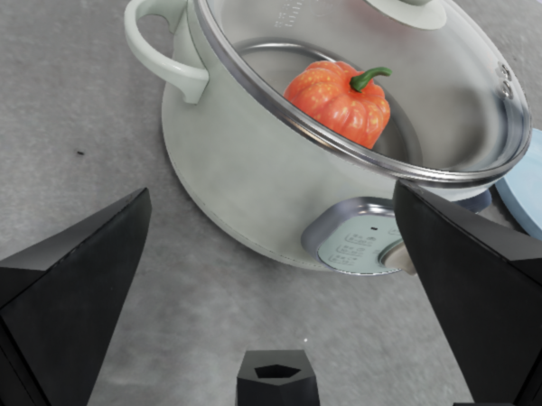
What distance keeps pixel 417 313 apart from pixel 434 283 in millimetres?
225

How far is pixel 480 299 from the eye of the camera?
90 millimetres

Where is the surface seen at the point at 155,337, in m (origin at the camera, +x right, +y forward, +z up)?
(-0.072, 0.232, -0.083)

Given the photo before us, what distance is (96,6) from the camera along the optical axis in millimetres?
364

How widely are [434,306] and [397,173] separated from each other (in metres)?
0.083

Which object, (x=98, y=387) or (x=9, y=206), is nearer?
(x=98, y=387)

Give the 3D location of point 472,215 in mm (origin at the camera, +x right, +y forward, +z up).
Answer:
(53, 102, -3)

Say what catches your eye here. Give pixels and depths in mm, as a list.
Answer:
- clear lid (373, 30): 197 mm
- green pot (325, 218): 206 mm

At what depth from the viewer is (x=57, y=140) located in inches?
10.83

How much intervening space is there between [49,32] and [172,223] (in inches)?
8.62

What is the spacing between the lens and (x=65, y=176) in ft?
0.863

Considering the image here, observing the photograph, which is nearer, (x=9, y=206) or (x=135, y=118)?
(x=9, y=206)

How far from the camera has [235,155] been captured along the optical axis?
205mm

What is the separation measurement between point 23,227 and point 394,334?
0.274 m

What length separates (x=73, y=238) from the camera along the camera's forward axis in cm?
9.4

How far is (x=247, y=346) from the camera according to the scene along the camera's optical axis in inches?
9.85

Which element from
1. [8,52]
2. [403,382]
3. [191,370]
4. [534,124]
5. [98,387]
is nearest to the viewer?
[98,387]

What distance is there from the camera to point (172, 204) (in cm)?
28.3
